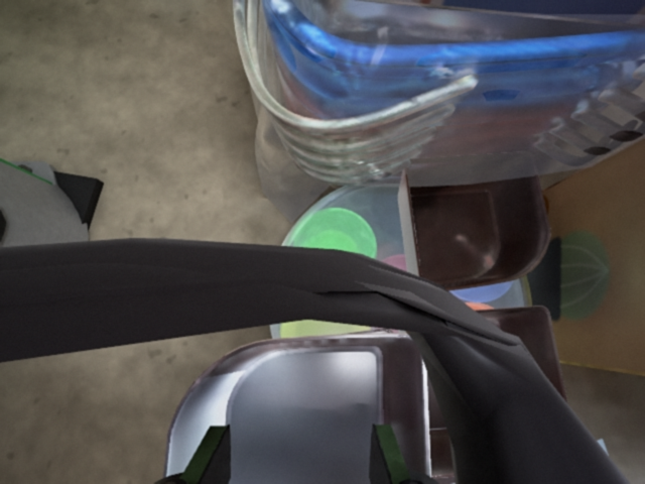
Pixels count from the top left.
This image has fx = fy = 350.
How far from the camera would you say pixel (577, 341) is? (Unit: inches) Approximately 9.7 in.
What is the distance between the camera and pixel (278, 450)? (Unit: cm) Approximately 18.4 cm.
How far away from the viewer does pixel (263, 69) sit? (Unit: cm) Approximately 21.7 cm.
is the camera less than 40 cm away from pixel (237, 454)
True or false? True.
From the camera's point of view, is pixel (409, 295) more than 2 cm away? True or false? True.
